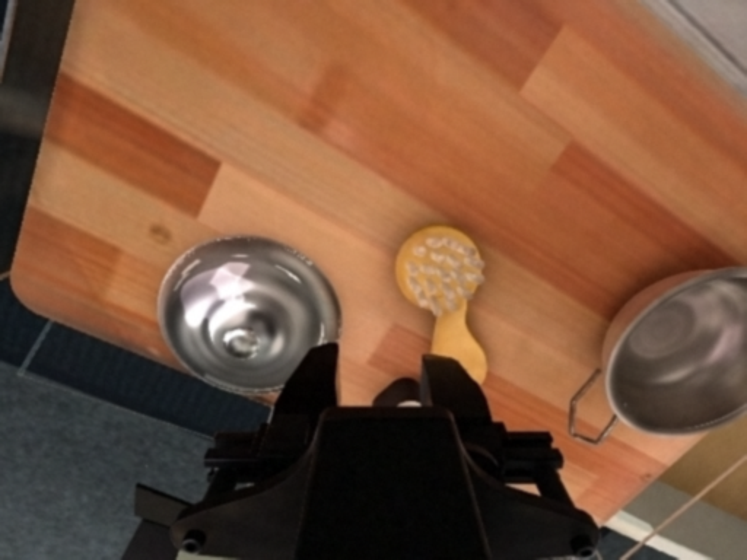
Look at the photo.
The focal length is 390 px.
Which would be closer to the fingertips, the silver pot lid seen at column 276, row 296 or the silver pot seen at column 699, row 388? Reply in plain English.
I'd say the silver pot lid.
What distance is the spot at pixel column 218, row 238 from the robot's fingertips (cm)? Reply in plain English.
About 9.7 centimeters straight-line.
What is the full left/right, up/down, forward/back move of the jaws toward the yellow brush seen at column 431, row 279 (cm)? Reply in plain English.
You'd move 2.4 centimeters to the right, 2.6 centimeters up and 3.8 centimeters forward.
Identify whether the spot at pixel column 706, row 285 is left or right of the gripper in the image. Reply in plain English.
Looks like right.
Please say distance from gripper finger tip until the spot at pixel column 737, row 349. [cm] Reply in plain English.
It's 19.7 centimeters.
how far do the fingers have to go forward to get to the spot at pixel column 706, row 285
[cm] Reply in plain English.
5.3 centimeters or so.
